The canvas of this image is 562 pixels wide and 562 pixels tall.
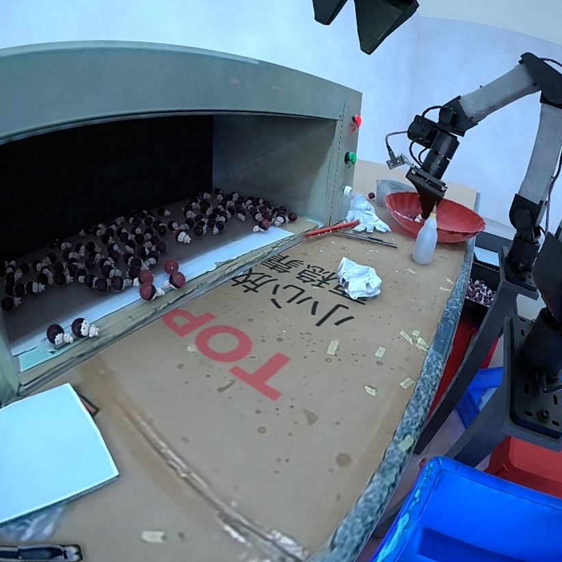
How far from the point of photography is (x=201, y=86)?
25.1 centimetres

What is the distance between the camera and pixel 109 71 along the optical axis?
0.575 ft

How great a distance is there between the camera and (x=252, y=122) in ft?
1.901

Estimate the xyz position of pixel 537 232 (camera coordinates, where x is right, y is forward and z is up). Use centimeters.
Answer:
(53.1, 45.9, 10.2)

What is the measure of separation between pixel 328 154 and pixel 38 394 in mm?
547

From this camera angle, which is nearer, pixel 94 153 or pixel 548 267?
pixel 548 267

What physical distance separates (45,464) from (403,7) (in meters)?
0.500

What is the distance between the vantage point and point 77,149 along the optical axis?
423 mm

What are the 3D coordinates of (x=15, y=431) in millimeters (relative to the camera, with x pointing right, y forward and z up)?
(-217, 154, -120)

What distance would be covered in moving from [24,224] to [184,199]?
376 millimetres

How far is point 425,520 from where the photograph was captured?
289 millimetres

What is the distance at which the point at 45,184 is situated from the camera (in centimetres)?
39.7

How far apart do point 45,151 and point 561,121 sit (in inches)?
35.65

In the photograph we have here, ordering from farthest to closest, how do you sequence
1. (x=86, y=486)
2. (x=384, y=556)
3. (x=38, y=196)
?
(x=38, y=196) > (x=384, y=556) > (x=86, y=486)

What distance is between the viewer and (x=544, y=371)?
8.63 inches

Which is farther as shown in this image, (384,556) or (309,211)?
(309,211)

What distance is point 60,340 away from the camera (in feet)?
0.793
